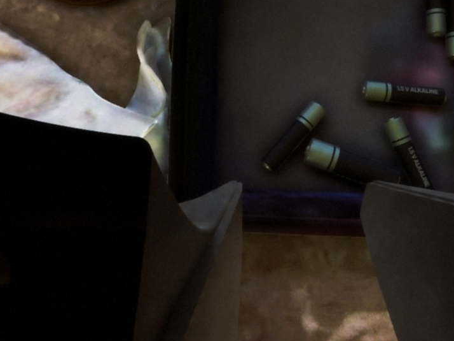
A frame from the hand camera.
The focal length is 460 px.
fingertip-to-battery @ (x=332, y=162) lateral offset = Right: 3.3 cm.
pixel (x=311, y=265) ahead of fingertips along the gripper's axis = 7.3 cm.
end effector approach offset of the battery @ (x=332, y=162) = 9.9 cm.
range to pixel (x=276, y=101) from gripper tips = 15.1 cm.
